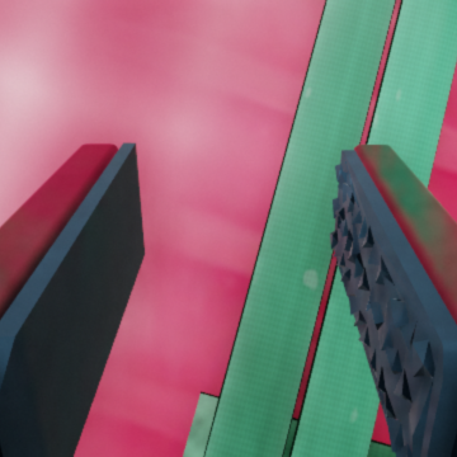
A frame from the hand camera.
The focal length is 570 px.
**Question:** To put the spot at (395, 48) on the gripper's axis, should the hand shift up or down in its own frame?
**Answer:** up

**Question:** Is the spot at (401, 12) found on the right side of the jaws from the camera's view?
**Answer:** yes

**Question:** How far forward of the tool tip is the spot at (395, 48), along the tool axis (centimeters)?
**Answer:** 4.7

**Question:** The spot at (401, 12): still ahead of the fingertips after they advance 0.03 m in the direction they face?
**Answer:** yes

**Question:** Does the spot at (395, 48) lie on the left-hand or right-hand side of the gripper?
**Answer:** right

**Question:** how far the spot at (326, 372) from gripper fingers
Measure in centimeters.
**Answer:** 4.5

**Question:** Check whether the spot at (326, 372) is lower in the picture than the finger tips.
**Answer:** yes

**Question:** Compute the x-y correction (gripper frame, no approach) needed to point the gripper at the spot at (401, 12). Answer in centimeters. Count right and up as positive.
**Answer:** 3.7, 2.6

